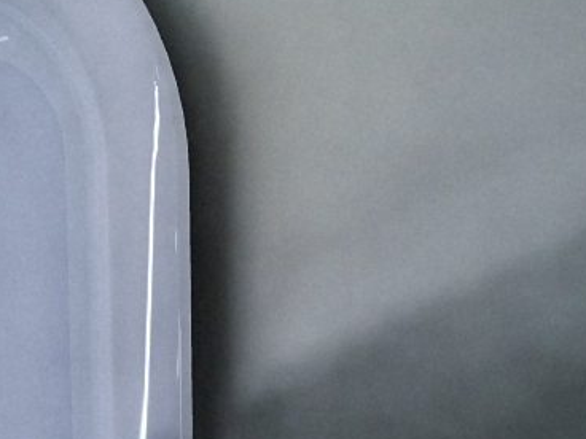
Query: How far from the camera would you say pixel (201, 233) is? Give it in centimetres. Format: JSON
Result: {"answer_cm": 14.1}
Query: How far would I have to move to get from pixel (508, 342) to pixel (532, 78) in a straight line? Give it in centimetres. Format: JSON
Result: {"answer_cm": 2.6}
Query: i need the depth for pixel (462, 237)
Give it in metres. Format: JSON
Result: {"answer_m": 0.128}
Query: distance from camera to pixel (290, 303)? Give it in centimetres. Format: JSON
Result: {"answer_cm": 13.7}
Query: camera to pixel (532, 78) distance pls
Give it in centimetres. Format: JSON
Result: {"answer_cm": 12.2}
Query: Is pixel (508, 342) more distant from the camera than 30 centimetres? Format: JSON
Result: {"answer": false}
